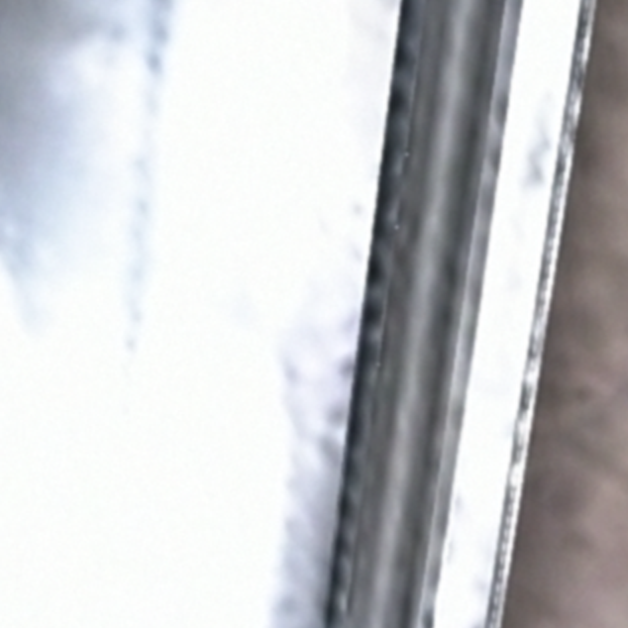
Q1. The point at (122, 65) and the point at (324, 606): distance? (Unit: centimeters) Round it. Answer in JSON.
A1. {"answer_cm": 7}

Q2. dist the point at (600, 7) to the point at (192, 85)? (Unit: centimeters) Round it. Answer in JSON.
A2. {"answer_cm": 5}

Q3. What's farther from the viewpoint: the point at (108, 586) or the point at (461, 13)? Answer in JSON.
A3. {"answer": "point at (108, 586)"}

